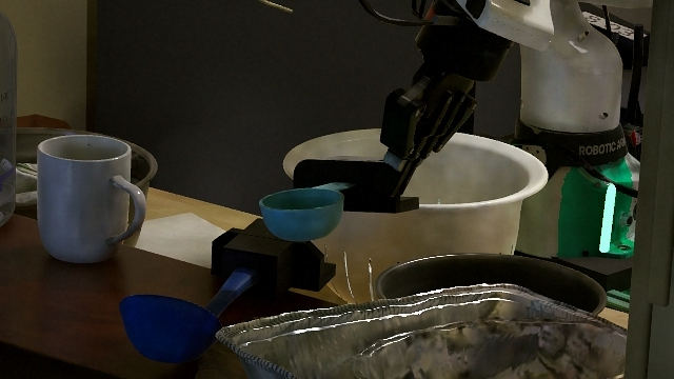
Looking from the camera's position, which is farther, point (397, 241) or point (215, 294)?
point (397, 241)

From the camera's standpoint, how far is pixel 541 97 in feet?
9.852

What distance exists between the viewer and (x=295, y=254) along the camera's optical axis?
2379mm

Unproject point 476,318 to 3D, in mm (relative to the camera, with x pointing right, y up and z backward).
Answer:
(113, -104, -2220)

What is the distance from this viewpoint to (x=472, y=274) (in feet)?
8.645

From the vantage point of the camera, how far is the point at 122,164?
7.898 feet

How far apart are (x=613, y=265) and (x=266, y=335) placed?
0.990 metres

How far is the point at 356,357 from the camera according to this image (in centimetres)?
210.8

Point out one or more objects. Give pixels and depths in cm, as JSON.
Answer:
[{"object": "turquoise scoop", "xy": [321, 207], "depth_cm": 226.3}, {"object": "white mug", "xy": [78, 190], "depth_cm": 239.3}, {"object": "blue ladle", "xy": [155, 333], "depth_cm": 215.4}]

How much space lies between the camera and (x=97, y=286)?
93.41 inches

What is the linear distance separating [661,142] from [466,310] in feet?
1.180

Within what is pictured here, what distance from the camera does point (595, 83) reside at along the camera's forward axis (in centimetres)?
298.8

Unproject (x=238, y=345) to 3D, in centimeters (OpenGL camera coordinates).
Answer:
(-7.4, -11.8, -206.5)

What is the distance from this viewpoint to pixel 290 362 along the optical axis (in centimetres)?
209.6

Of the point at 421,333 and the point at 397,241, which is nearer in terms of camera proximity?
the point at 421,333

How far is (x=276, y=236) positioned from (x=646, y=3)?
0.721 m

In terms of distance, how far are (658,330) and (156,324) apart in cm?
42.4

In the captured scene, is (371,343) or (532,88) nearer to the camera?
(371,343)
